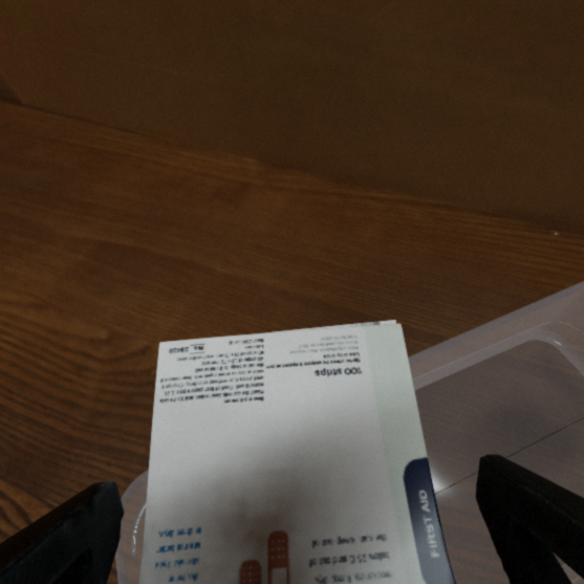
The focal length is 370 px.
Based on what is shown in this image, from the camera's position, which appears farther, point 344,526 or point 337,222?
point 337,222

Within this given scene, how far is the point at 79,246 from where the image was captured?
37.6 cm

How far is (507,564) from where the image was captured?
0.081 metres

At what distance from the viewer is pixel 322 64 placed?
1.046ft

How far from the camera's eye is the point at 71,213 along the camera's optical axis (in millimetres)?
404

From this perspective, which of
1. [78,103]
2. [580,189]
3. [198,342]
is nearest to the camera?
[198,342]

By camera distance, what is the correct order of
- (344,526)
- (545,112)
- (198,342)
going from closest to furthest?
(344,526) < (198,342) < (545,112)

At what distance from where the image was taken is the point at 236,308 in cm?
32.6

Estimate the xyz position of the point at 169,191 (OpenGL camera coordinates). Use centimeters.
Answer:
(-13.4, 11.1, -41.5)

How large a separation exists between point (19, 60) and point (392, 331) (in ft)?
1.908

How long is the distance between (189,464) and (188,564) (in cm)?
2.1

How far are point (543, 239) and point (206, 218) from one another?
1.078 feet

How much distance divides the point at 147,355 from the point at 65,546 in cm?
24.7

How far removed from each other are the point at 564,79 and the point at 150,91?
1.278 feet

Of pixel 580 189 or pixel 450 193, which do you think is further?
pixel 450 193

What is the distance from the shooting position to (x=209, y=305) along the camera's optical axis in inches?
12.96

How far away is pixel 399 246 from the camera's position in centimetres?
35.3

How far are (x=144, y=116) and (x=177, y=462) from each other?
460mm

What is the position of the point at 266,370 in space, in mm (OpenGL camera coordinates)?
(-7, -24, -114)

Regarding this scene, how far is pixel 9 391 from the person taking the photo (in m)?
0.296

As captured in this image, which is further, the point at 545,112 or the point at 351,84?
the point at 351,84

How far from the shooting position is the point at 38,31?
0.415 m

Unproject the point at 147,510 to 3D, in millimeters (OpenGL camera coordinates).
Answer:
(-36, -54, -94)
